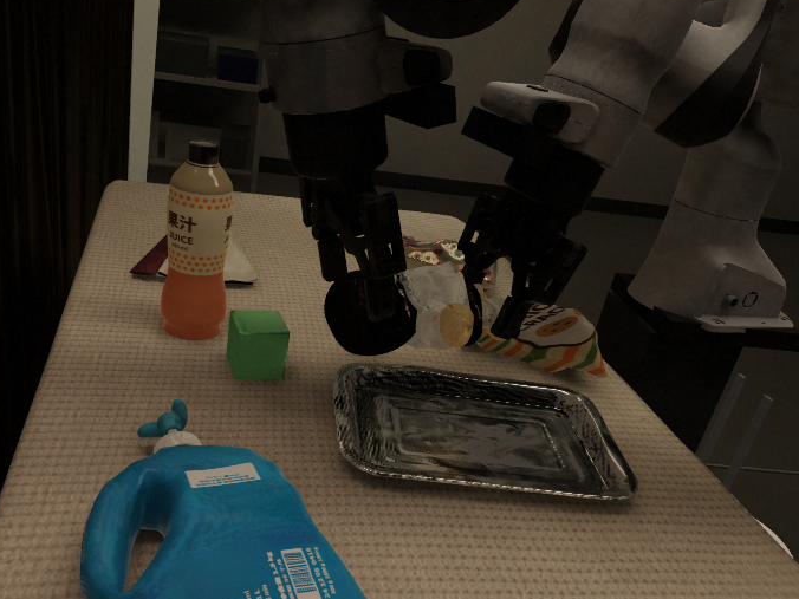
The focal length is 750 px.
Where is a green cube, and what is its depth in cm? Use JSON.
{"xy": [255, 347], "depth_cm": 70.6}
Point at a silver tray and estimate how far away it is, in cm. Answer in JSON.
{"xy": [453, 422], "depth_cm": 70.7}
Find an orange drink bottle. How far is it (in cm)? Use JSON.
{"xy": [207, 202], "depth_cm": 70.7}
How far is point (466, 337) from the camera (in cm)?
59.4
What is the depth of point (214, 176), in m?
0.708
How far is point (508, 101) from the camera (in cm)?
59.1
